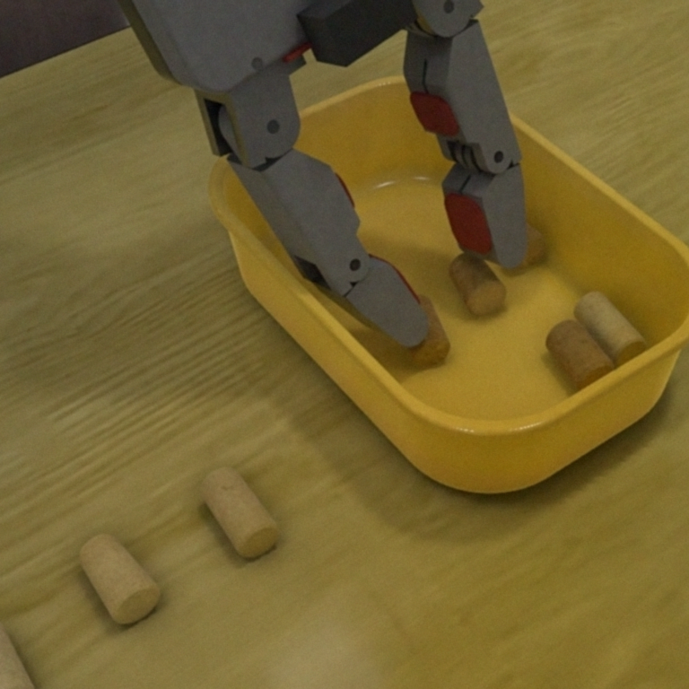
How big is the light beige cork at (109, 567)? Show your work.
True size ≈ 4.0 cm
Edges: (89, 541), (145, 615)
Size in pixels = √((145 − 89)² + (615 − 541)²) = 93 px
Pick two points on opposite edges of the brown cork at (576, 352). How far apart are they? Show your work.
True size ≈ 2.0 cm
Edges: (560, 365), (593, 340)
Size in pixels = √((593 − 560)² + (365 − 340)²) = 41 px
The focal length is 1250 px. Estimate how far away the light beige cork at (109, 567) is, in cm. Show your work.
Depth = focal length × true size ÷ size in pixels = 1250 × 4.0 ÷ 93 = 53.8 cm
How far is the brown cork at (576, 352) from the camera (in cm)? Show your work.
Depth = focal length × true size ÷ size in pixels = 1250 × 2.0 ÷ 41 = 61.0 cm
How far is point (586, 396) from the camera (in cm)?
52.7
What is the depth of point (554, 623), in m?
0.527
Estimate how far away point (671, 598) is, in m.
0.536
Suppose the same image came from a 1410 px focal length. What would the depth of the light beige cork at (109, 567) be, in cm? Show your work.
Depth = focal length × true size ÷ size in pixels = 1410 × 4.0 ÷ 93 = 60.6 cm
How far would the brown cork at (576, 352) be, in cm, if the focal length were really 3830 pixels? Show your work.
Depth = focal length × true size ÷ size in pixels = 3830 × 2.0 ÷ 41 = 186.8 cm
